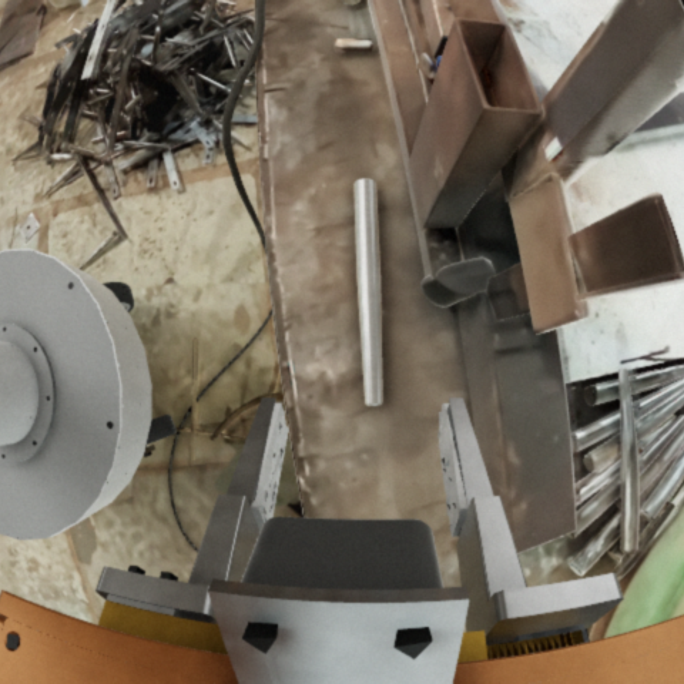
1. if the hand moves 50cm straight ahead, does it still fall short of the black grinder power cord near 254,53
No
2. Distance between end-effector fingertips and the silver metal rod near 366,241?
16.3cm
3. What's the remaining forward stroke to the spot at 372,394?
10.2cm
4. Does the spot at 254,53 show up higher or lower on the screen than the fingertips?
Higher
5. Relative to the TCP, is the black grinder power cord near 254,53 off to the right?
No
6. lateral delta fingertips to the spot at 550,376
Right: 10.9cm
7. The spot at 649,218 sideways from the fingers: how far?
Right: 8.5cm
